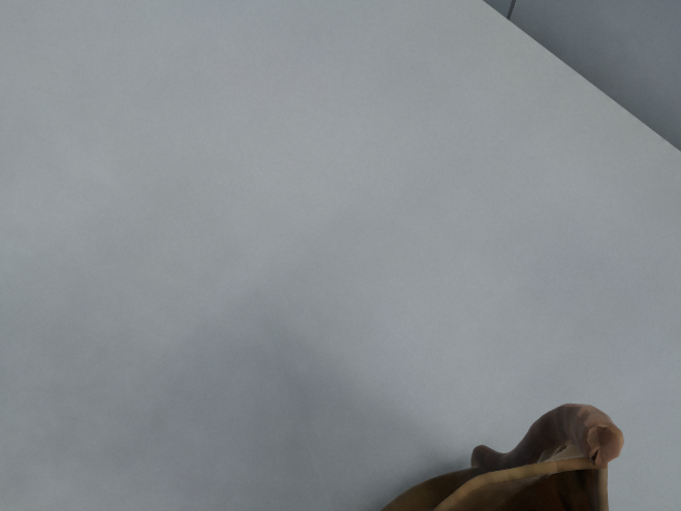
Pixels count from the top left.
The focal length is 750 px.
How far is point <228, 284> from where the picture was taken?
=> 41.0 cm
what is distance of point <266, 478> to the camera
=> 37.6 cm
From this vantage point, how far off is point <186, 192>?
=> 42.9 cm
